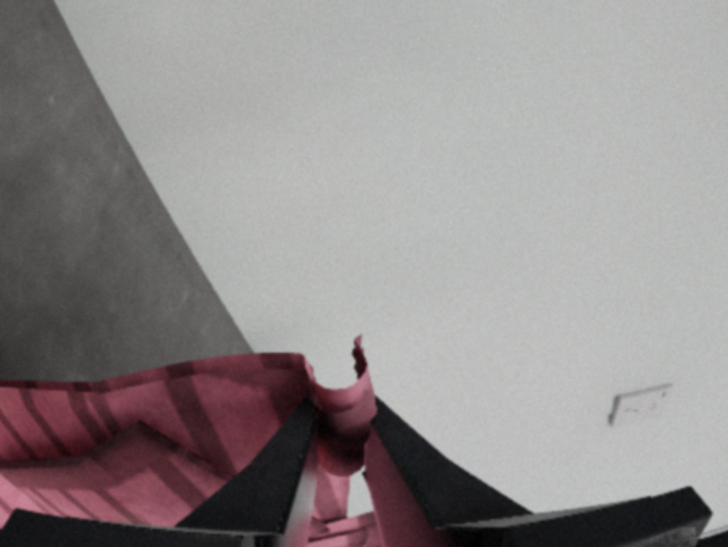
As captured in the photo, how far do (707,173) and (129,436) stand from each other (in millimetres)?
492

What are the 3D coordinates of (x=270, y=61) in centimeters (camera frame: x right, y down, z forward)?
(-6.7, -16.0, 33.5)

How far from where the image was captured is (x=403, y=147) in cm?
38.3

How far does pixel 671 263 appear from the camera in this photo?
0.452 meters

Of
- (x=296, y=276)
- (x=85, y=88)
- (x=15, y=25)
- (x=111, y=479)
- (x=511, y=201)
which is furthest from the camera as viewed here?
(x=296, y=276)

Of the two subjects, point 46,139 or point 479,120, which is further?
point 479,120

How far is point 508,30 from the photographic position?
31.4cm

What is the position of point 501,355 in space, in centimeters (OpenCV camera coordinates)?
(16.4, 9.5, 55.3)

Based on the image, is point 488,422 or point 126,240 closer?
point 126,240

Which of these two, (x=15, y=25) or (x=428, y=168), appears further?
(x=428, y=168)

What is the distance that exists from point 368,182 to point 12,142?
279mm

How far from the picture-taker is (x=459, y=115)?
0.362 metres

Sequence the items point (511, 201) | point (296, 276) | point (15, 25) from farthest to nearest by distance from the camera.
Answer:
point (296, 276) > point (511, 201) > point (15, 25)

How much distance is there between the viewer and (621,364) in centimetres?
56.5

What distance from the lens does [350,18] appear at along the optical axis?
0.313 metres

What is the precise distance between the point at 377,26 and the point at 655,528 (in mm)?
341

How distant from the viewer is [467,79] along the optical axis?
34.2 centimetres

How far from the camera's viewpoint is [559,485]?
81.3cm

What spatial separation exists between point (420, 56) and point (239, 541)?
1.137 ft

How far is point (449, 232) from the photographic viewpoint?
43.9 centimetres

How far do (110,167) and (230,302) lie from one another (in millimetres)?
210

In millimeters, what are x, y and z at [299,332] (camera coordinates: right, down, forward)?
(-72, 66, 538)

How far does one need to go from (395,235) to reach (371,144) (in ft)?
0.312
